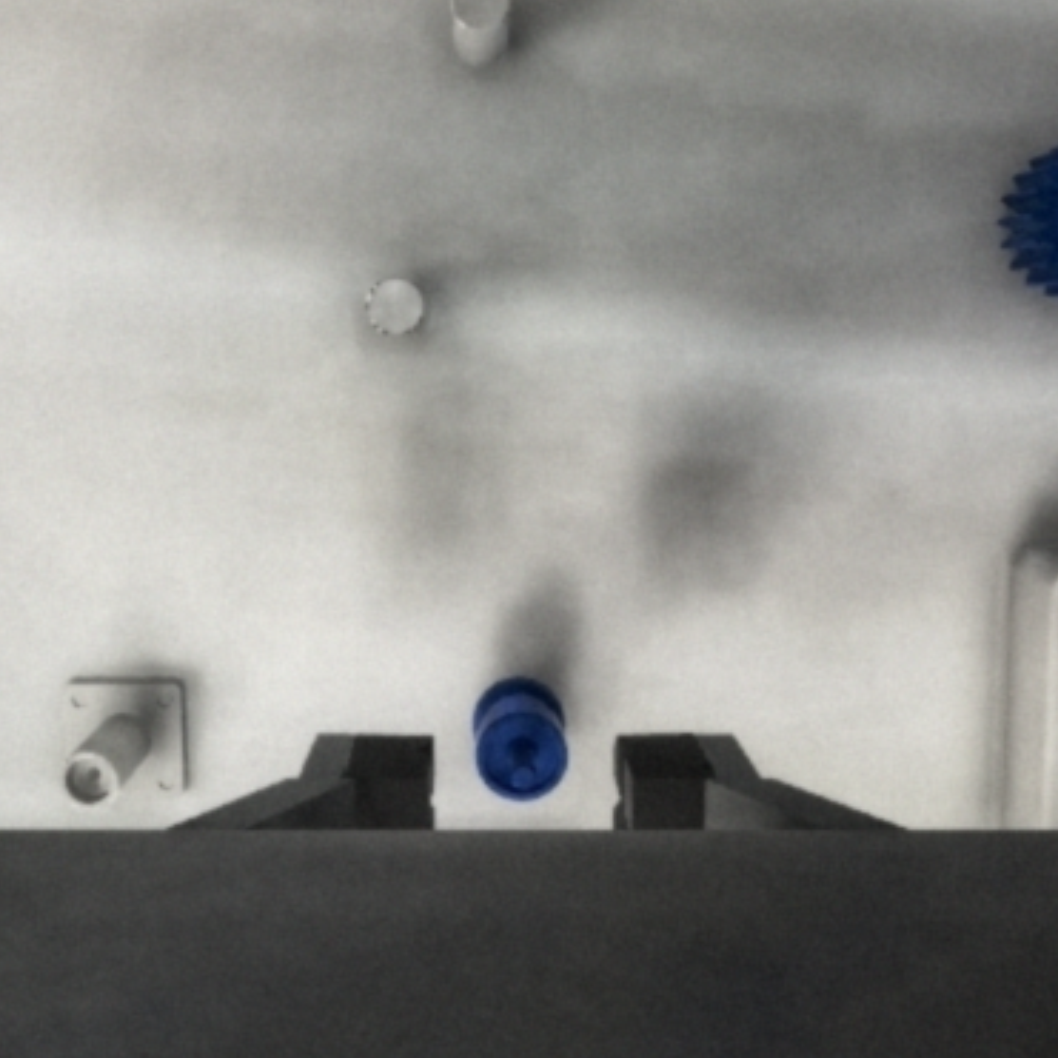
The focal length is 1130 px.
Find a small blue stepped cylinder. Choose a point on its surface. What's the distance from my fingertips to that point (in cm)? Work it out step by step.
Where the fingertips would meet: at (523, 787), depth ≈ 14.5 cm
Small blue stepped cylinder: at (520, 725), depth ≈ 15.5 cm
Forward = object depth - fingertip depth = 15.5 - 14.5 = 1.0 cm
Right of the fingertips ≈ 0.0 cm
Down from the fingertips ≈ -0.5 cm
Straight-line distance = sqrt(forward^2 + right^2 + down^2) = sqrt(1.0^2 + 0.0^2 + (-0.5)^2) = 1.1 cm
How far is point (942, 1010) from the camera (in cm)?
6.8
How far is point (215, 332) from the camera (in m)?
0.164
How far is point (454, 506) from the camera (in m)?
0.166
